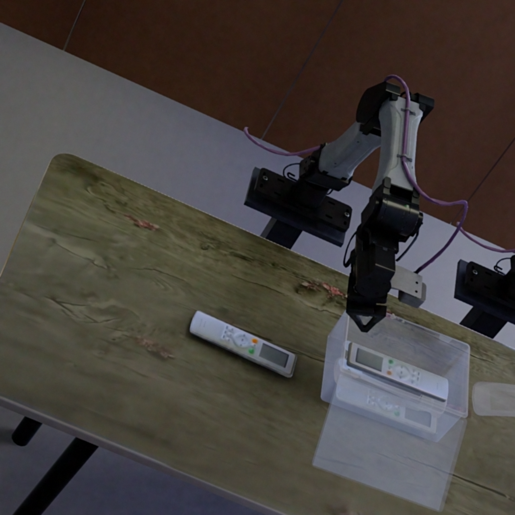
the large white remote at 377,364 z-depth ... 2.67 m.
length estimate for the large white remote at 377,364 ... 0.20 m.
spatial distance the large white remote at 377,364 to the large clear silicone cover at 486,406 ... 0.21 m.
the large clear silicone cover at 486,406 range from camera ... 2.61 m.
